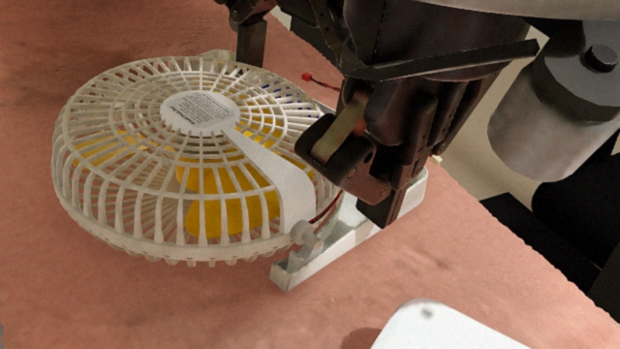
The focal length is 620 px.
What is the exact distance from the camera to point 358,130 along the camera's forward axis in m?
0.26

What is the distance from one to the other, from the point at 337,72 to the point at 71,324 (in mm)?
318

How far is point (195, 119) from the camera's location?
0.34 m

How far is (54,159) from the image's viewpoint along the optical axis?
32.6 centimetres

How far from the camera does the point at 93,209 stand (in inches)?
13.84

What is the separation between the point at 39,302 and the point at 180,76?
15.3cm

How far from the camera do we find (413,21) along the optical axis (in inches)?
8.71

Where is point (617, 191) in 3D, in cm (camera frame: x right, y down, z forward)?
(48.7, 2.7, 99.0)

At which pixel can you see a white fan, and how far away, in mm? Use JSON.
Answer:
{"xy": [254, 174], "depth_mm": 343}

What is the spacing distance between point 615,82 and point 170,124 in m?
0.23

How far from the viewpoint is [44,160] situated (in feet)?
1.24

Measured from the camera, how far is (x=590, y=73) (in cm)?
16.2

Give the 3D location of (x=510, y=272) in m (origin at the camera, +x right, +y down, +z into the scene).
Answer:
(0.116, 0.057, 0.362)

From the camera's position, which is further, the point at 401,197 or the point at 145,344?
the point at 401,197

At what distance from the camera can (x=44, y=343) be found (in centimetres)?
27.9

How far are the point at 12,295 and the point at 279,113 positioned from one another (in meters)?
0.20

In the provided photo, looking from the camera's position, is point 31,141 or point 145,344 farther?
point 31,141

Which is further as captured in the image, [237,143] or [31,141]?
[31,141]
